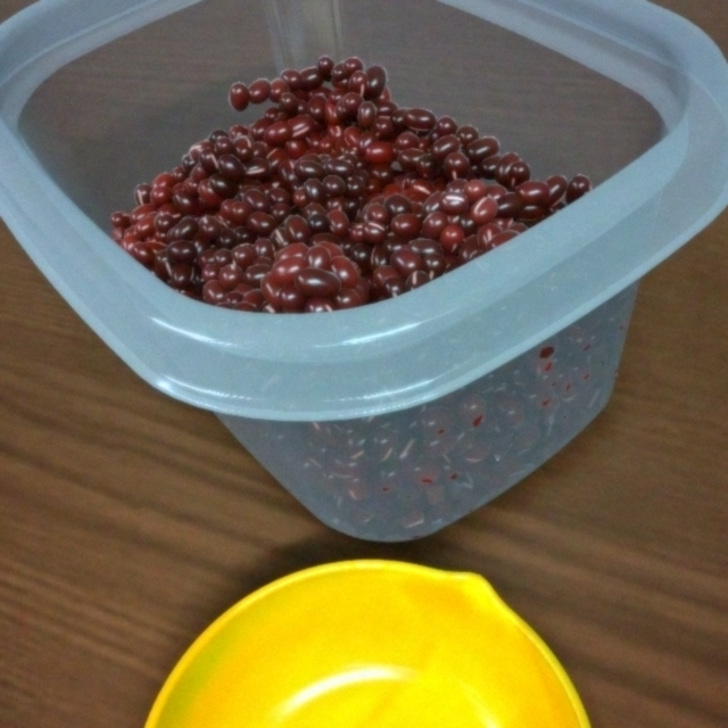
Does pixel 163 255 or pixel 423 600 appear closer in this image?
pixel 423 600

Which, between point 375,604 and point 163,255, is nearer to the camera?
point 375,604

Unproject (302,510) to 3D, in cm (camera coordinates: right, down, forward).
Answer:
(-1.3, 3.2, 19.9)

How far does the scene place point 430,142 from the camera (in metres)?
0.229

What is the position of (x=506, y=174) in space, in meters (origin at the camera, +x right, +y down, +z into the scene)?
(0.032, -0.042, 0.206)

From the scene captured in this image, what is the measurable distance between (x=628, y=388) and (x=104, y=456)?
124 mm

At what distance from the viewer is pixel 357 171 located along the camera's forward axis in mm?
231

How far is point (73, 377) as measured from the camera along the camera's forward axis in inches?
9.49

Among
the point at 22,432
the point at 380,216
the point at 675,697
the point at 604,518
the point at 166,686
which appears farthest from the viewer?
the point at 22,432

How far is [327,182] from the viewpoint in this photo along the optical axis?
0.725ft

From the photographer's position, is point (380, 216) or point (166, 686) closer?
point (166, 686)

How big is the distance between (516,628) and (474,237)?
8.4 centimetres

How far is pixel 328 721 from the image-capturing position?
0.519ft

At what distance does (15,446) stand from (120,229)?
61mm

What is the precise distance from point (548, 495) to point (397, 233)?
6.6 cm

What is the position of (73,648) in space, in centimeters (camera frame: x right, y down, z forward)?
(-5.8, 5.7, 18.4)

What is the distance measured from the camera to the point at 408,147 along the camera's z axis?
0.227m

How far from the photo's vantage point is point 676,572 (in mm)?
174

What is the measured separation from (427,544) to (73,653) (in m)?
0.074

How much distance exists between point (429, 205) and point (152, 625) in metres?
0.106

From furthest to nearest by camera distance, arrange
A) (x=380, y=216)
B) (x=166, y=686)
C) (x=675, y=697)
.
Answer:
(x=380, y=216) → (x=675, y=697) → (x=166, y=686)

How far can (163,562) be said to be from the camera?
0.195 metres

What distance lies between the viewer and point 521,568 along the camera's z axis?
180 millimetres
